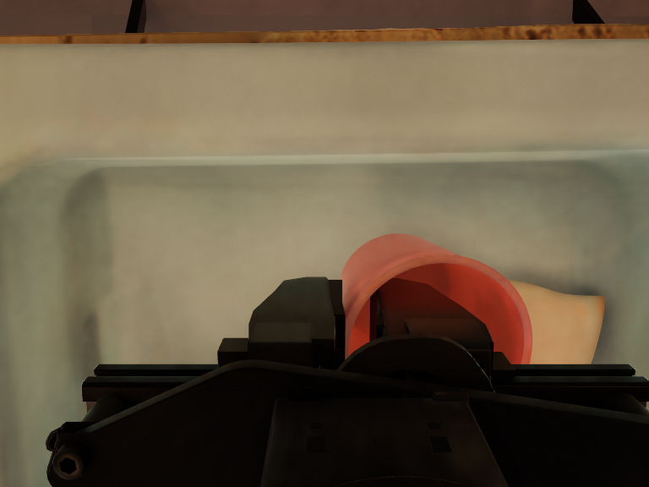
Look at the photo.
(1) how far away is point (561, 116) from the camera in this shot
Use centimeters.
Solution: 18.1 centimeters
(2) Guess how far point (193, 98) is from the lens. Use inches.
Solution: 6.7 inches
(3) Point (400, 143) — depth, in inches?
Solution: 7.0 inches
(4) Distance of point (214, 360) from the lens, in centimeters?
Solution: 24.3 centimeters
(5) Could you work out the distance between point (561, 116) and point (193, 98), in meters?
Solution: 0.095 meters
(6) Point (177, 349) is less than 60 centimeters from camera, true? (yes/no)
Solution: yes
